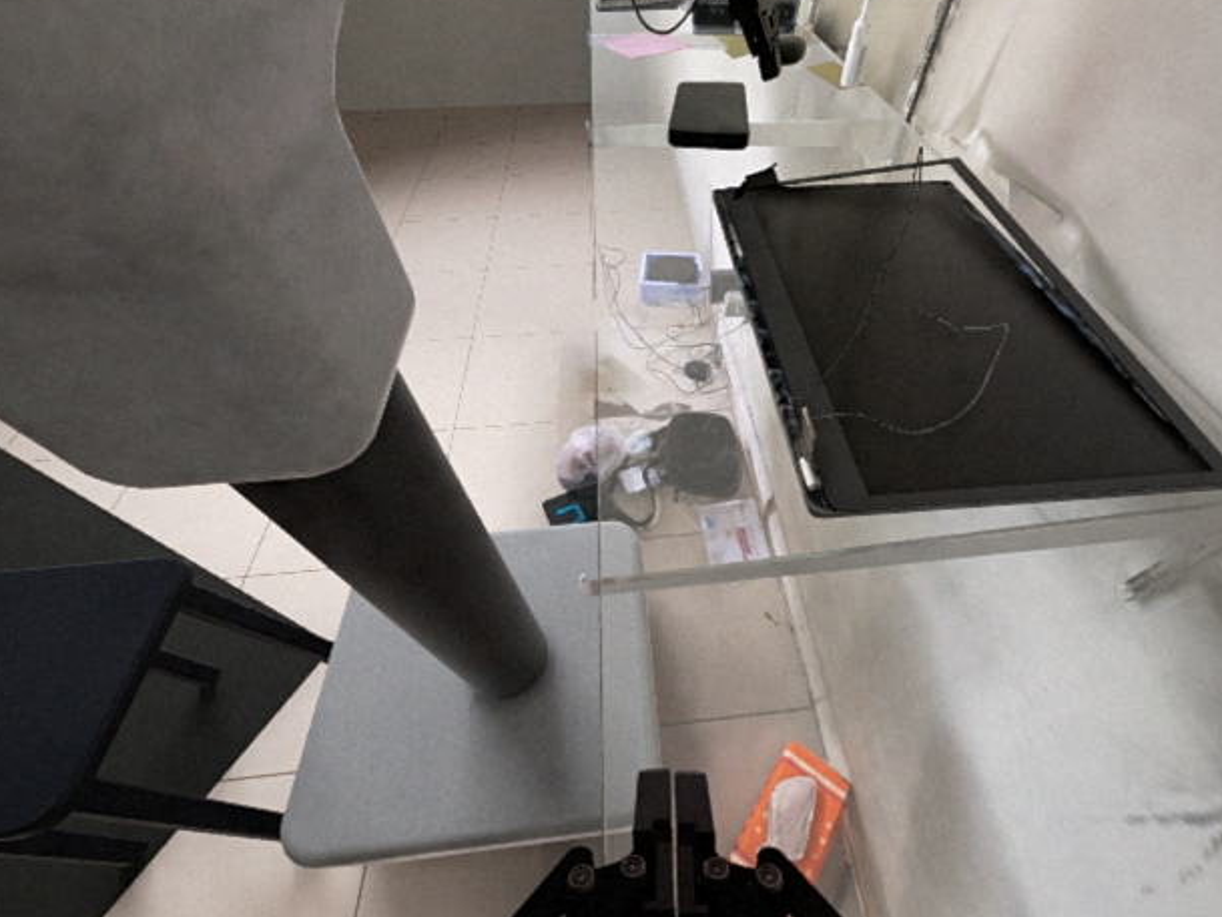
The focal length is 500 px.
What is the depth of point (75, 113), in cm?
12.2
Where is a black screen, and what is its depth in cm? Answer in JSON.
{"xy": [946, 390], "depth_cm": 28.7}
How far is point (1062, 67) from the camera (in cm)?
38.0
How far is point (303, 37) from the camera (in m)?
0.215
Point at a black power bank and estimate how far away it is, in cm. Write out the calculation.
Pixel: (693, 113)
Opposite edges: (670, 115), (748, 115)
Apparent size = 748 - 670 = 78 px
Actual size ≈ 8.1 cm
Depth = focal length * actual size / apparent size = 500 * 8.1 / 78 = 51.9 cm
